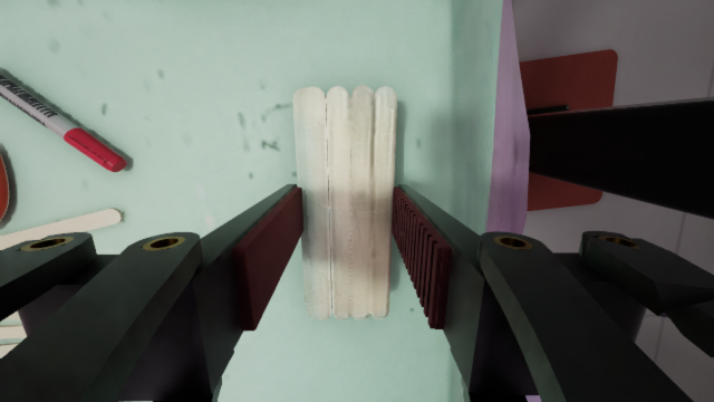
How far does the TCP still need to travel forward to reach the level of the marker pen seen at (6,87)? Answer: About 1.0 inches.
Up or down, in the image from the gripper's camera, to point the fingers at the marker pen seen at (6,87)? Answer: Up in the wrist-cam view.
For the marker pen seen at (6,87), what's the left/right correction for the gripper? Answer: 6.8 inches left, more or less.
